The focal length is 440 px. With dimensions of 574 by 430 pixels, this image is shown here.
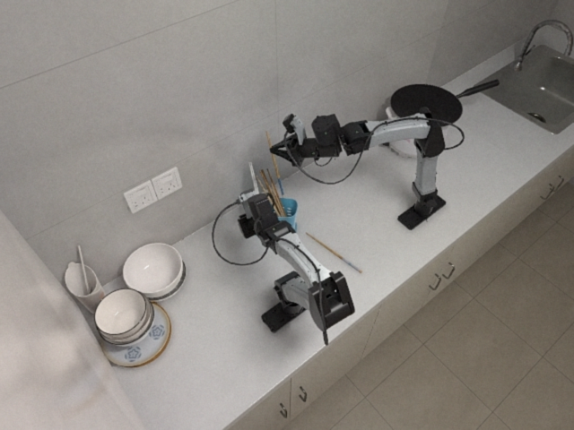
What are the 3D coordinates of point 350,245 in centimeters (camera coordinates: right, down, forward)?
(22.1, 10.8, 154.4)

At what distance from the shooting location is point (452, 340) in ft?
7.14

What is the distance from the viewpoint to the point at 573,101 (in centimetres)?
230.4

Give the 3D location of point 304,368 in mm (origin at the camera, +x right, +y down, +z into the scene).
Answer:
(57, 501, 1441)

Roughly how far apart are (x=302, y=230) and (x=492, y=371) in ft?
4.08

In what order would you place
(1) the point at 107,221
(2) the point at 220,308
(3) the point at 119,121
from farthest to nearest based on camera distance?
(2) the point at 220,308 → (1) the point at 107,221 → (3) the point at 119,121

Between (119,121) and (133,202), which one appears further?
(133,202)

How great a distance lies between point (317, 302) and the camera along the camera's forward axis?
1.01 metres

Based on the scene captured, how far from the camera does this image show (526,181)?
5.688 feet

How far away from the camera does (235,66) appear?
1226 mm

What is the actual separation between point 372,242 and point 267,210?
1.680ft

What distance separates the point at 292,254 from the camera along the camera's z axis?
3.621 feet

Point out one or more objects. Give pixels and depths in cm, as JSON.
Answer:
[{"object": "white bowl", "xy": [161, 266], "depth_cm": 146.8}, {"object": "stacked bowl", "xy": [113, 321], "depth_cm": 129.0}]

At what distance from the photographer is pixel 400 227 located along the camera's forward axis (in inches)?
62.71

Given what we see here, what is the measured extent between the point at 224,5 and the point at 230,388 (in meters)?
1.02

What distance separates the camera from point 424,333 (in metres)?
2.20

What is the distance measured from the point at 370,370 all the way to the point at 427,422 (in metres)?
0.32

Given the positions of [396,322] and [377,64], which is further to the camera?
[396,322]
